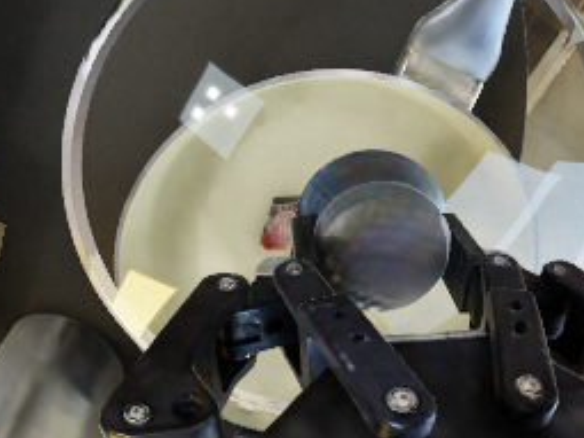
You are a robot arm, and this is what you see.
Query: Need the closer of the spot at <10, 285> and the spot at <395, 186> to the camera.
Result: the spot at <395, 186>
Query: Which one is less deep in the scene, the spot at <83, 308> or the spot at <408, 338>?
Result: the spot at <408, 338>
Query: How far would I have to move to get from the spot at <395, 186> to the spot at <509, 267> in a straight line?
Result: 45 mm
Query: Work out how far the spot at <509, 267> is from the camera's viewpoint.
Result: 120 mm
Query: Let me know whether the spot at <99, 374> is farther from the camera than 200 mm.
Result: yes
